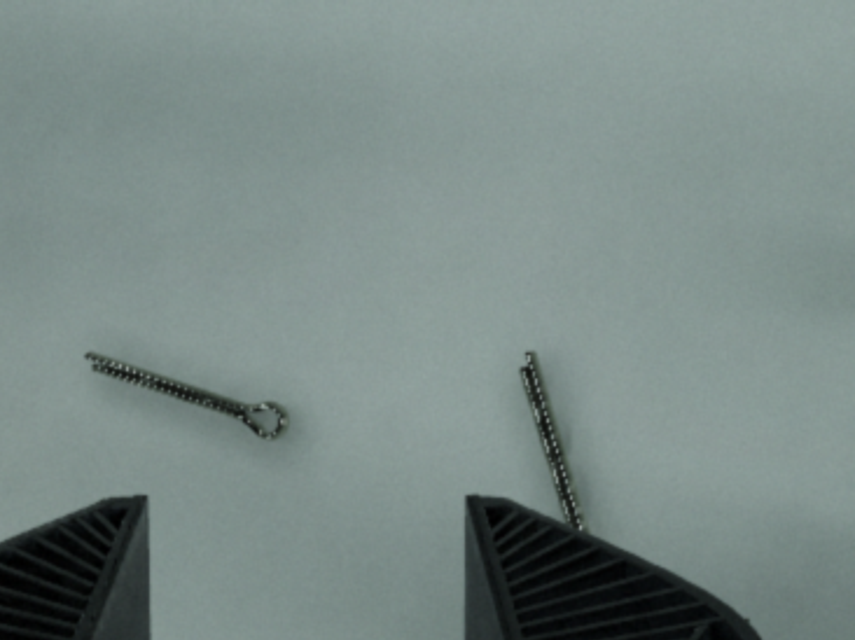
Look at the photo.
Please state the horizontal and vertical adjustment that aligns the gripper's axis with point (x=842, y=185).
=> The move is 9.2 centimetres to the right and 3.8 centimetres up.
tcp to the long silver cotter pin at (x=531, y=377) along the approach axis, how far
=> Roughly 10.2 centimetres ahead of the tips.
From the camera, how far is point (x=274, y=94)?
=> I'd estimate 29.8 centimetres.
Give the horizontal offset in the image from the fingertips to the long silver cotter pin at (x=531, y=377).
=> That's 3.7 centimetres to the right.
